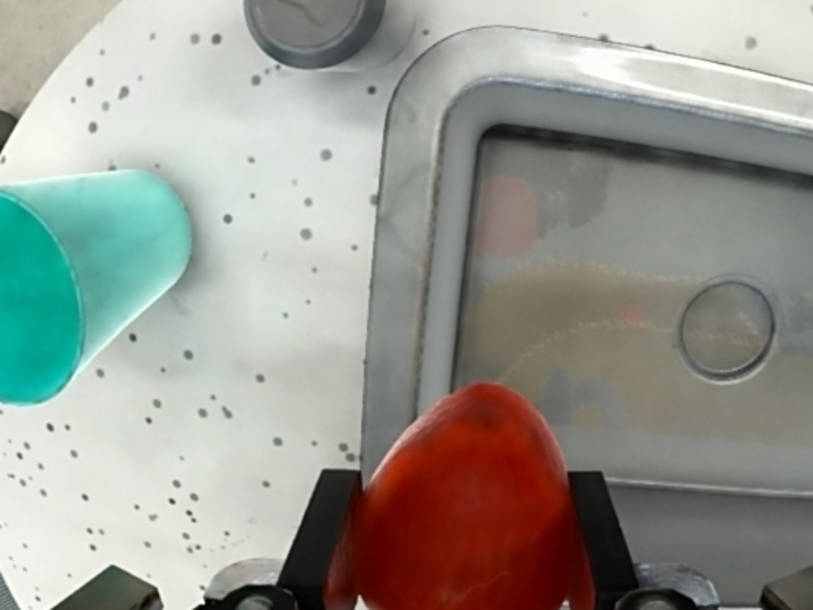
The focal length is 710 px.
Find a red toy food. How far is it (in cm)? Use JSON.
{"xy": [490, 470], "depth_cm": 11.0}
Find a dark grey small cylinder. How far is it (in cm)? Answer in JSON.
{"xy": [307, 27], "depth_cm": 11.8}
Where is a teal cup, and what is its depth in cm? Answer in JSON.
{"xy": [24, 247], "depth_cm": 15.7}
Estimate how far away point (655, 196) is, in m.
0.24
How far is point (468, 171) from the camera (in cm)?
22.7
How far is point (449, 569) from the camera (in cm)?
10.3
